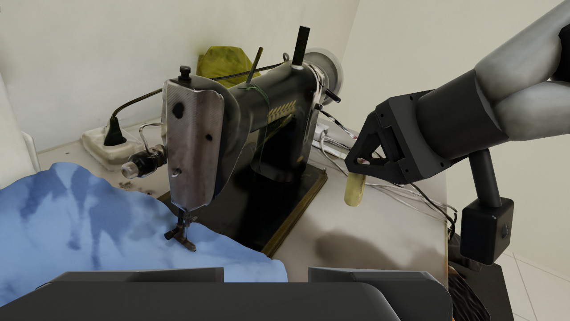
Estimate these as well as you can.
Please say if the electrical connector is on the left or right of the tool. Easy: left.
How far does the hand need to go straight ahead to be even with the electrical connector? Around 31.7 cm forward.
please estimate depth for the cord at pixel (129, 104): It's about 41.4 cm away.
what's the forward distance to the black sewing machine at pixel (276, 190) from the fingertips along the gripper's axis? 33.9 cm or so.
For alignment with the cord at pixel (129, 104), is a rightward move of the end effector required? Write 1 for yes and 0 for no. 0
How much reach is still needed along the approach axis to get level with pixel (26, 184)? Close to 15.1 cm.
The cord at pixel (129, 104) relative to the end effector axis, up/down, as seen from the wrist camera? You need 12.8 cm up.
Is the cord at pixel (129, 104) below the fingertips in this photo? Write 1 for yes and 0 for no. 0.
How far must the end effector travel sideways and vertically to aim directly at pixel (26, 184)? 24.5 cm to the left and 2.7 cm up to line up with pixel (26, 184).
